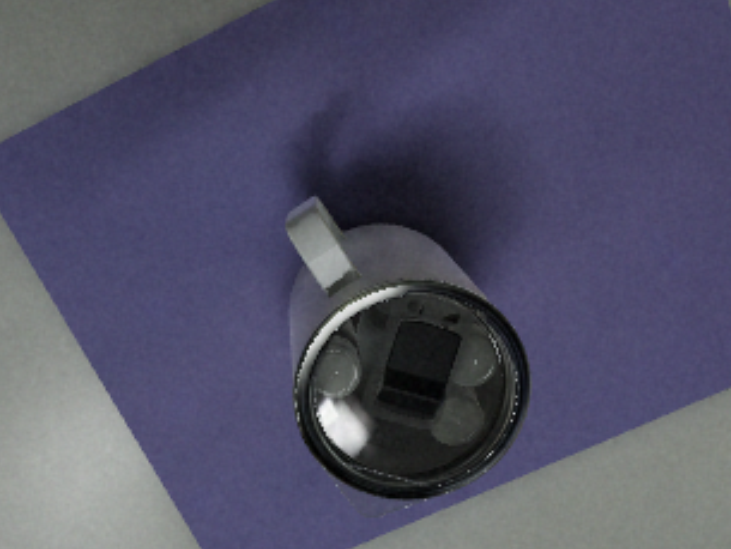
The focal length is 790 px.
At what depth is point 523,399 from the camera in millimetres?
288

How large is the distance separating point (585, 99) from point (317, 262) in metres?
0.158

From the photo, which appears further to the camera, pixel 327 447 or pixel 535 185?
pixel 535 185

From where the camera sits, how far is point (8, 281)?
36.0cm

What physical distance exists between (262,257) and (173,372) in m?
0.073

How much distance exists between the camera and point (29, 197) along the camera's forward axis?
0.348m

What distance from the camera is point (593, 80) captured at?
1.198 ft

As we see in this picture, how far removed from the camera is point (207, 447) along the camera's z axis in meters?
0.390

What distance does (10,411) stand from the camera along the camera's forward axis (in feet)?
1.234

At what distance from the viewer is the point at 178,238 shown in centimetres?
36.1

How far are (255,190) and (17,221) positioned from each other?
110 millimetres

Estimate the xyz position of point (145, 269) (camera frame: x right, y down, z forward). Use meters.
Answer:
(-0.104, -0.002, 0.363)

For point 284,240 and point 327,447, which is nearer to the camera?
point 327,447

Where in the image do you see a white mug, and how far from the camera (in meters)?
[382, 250], 0.318 meters

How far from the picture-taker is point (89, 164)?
1.140 feet

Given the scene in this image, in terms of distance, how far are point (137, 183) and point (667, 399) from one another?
28.0 cm

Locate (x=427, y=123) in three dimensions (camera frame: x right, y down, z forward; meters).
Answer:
(0.027, -0.067, 0.361)
